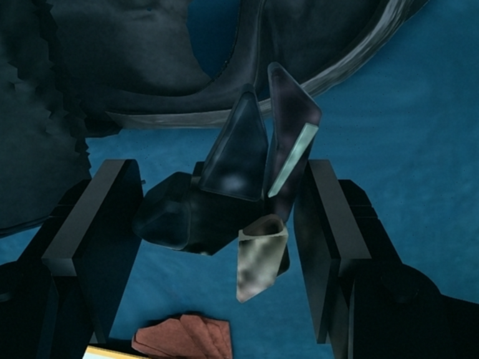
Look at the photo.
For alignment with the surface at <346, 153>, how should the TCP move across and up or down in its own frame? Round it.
It's 8 cm right and 6 cm down.

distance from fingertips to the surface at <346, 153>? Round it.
It's 17 cm.

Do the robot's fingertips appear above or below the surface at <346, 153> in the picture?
The robot's fingertips appear below the surface at <346, 153> in the picture.

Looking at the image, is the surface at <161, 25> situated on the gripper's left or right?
Going by the photo, left.

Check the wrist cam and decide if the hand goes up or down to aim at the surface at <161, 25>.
Go up to aim at the surface at <161, 25>.

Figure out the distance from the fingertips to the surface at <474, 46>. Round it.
19 cm.

